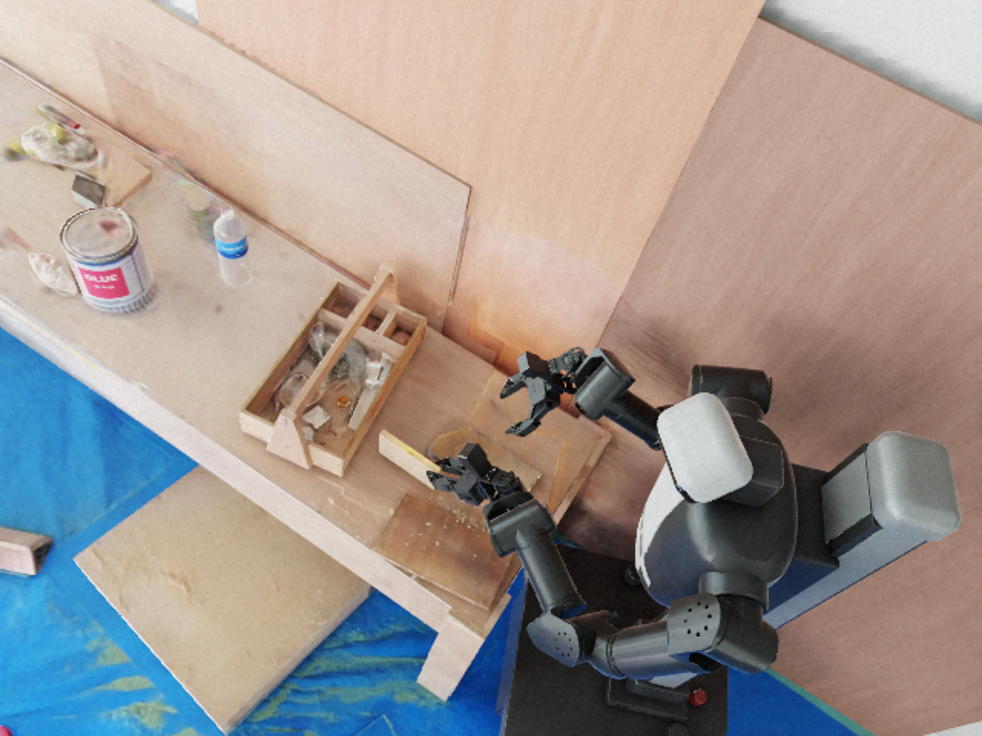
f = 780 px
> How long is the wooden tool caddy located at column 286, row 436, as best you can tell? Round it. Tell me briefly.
Approximately 0.5 m.
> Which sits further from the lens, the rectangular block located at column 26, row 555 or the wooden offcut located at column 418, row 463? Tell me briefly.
The rectangular block, I'd say.
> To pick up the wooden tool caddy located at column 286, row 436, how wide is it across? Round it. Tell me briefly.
I'd estimate 0.3 m.
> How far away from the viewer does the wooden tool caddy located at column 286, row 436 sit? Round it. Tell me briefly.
Looks like 1.8 m.
